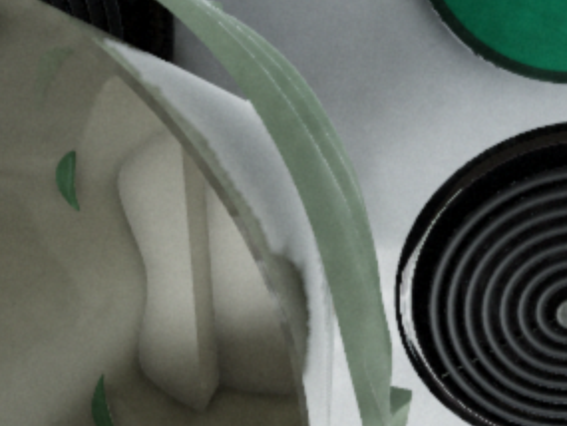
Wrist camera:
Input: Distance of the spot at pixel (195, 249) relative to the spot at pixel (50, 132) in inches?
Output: The straight-line distance between the spot at pixel (50, 132) and the spot at pixel (195, 249) is 4.5in.
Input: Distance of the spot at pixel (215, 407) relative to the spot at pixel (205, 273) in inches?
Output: The straight-line distance between the spot at pixel (205, 273) and the spot at pixel (215, 407) is 4.1in.
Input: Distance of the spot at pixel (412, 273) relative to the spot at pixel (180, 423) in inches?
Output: The straight-line distance between the spot at pixel (180, 423) and the spot at pixel (412, 273) is 7.8in.
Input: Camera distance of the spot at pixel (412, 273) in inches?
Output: From the lens, the spot at pixel (412, 273) is about 10.4in away.
